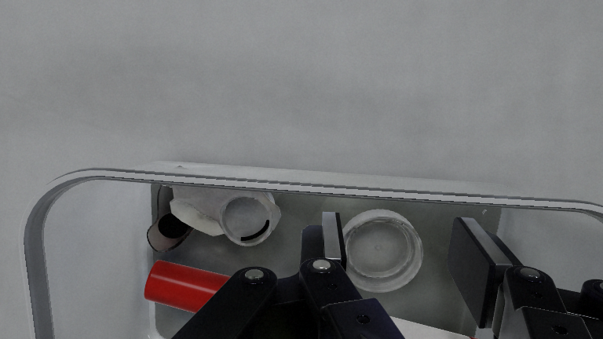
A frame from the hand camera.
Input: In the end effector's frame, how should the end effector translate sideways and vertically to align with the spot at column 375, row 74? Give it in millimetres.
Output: Left by 8 millimetres, up by 59 millimetres
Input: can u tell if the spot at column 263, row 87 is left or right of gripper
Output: Left
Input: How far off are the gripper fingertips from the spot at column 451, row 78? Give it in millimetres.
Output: 61 millimetres
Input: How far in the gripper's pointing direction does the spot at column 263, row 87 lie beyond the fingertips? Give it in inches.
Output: 0.3 inches
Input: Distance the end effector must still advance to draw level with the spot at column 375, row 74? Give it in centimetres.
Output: 0.8 centimetres
